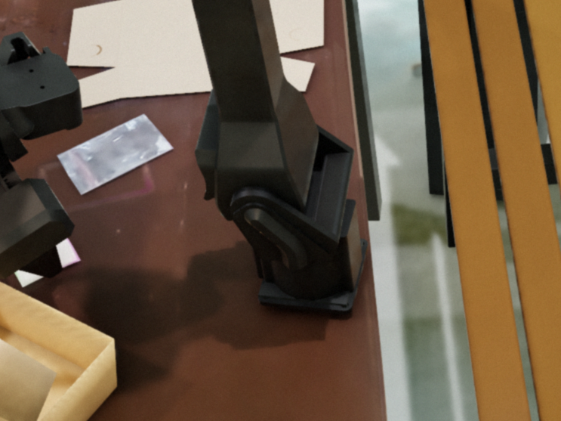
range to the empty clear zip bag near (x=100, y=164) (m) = 1.186
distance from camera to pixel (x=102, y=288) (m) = 1.105
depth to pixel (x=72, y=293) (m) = 1.105
